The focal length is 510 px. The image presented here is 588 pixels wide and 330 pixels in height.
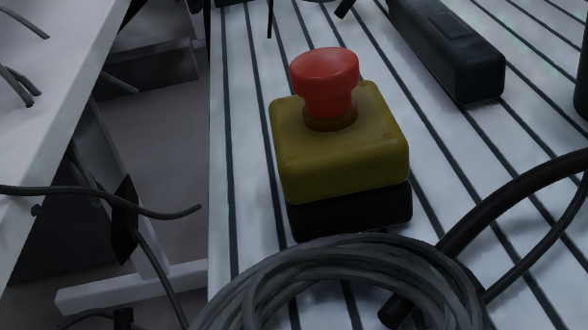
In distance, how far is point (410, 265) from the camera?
9.49 inches

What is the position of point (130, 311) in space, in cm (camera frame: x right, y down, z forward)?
(-8.0, 7.1, 25.1)

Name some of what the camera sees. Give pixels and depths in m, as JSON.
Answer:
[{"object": "emergency stop button", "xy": [351, 143], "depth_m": 0.272}, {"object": "black elongated box", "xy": [428, 30], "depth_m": 0.422}]

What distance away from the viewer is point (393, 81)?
0.44 m

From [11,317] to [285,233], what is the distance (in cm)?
129.5

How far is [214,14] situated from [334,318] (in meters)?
0.49

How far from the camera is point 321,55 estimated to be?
274mm

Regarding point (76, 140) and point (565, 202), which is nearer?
point (565, 202)

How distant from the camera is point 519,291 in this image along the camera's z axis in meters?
0.26

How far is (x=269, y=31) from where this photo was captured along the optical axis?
532 millimetres

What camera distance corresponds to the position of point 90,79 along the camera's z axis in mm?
321

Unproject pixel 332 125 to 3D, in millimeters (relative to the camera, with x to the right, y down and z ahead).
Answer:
(21, -22, 282)

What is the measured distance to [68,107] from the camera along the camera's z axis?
0.917ft

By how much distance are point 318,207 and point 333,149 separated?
0.116ft

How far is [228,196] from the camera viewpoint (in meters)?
0.35

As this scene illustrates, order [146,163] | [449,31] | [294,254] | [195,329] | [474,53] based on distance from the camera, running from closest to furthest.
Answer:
[195,329] → [294,254] → [474,53] → [449,31] → [146,163]

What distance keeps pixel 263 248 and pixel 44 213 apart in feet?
3.80

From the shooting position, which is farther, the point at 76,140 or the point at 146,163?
the point at 146,163
